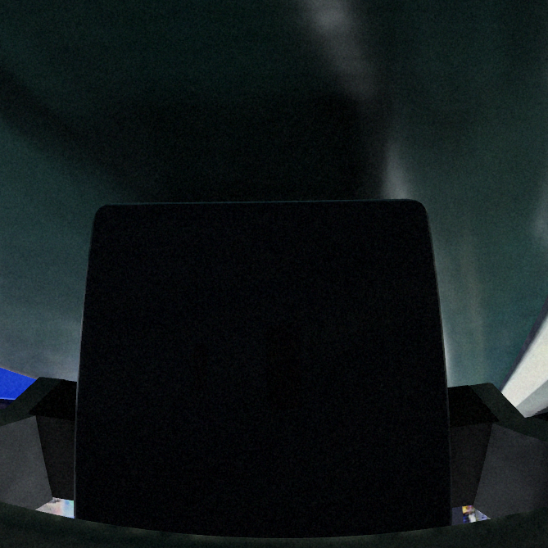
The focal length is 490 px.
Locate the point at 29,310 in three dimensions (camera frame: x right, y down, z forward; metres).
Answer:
(-0.104, 0.019, 0.193)

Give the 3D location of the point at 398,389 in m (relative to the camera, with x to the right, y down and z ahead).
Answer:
(0.018, 0.017, 0.069)

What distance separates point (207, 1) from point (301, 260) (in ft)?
0.14

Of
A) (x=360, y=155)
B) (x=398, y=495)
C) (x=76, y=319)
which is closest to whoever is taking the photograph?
(x=398, y=495)

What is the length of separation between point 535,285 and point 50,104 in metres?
0.19

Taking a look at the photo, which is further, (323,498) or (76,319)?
(76,319)

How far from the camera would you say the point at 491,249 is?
0.481 ft

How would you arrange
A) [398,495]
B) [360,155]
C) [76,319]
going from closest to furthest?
1. [398,495]
2. [360,155]
3. [76,319]

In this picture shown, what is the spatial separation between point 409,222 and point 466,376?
34.9cm

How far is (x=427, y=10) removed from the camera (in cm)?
6.4

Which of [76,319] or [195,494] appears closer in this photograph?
[195,494]

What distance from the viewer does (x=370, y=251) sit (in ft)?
0.24

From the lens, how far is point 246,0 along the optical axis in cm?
6.2

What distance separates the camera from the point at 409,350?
7.0 centimetres

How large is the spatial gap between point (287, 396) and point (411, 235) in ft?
0.10

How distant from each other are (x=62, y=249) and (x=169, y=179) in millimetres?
53

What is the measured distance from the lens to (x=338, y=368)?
2.75 inches

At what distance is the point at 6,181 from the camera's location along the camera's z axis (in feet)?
0.34

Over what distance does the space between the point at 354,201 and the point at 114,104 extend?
0.05 meters

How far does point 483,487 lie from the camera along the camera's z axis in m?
0.07

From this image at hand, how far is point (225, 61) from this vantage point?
0.240ft

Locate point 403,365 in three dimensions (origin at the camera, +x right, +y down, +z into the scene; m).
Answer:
(0.019, 0.014, 0.070)
